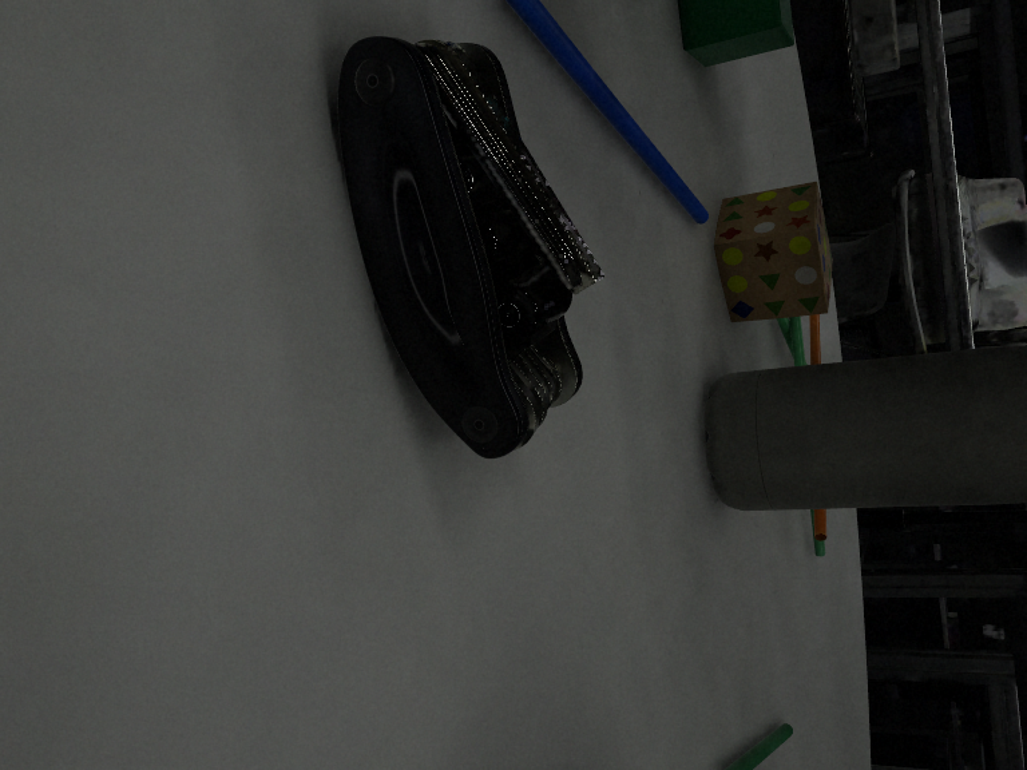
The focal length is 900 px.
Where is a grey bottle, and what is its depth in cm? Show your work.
Location: (752, 445)
Endpoints: (864, 359), (868, 507)
Size in the image = √((868 − 864)² + (507 − 359)²) = 148 px
Actual size ≈ 6.8 cm
Distance from the camera = focal length × actual size ÷ size in the image = 900 × 6.8 ÷ 148 = 41.4 cm
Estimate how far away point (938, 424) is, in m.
0.382
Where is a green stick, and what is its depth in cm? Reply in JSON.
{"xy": [774, 741], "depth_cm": 48.5}
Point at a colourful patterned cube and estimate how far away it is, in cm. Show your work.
Location: (753, 266)
Endpoints: (761, 191), (785, 318)
Size in the image = √((785 − 761)² + (318 − 191)²) = 129 px
Actual size ≈ 7.5 cm
Distance from the camera = focal length × actual size ÷ size in the image = 900 × 7.5 ÷ 129 = 52.3 cm
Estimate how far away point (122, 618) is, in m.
0.127
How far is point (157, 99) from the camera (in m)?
0.141
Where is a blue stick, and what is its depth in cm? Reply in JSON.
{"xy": [595, 94], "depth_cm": 31.8}
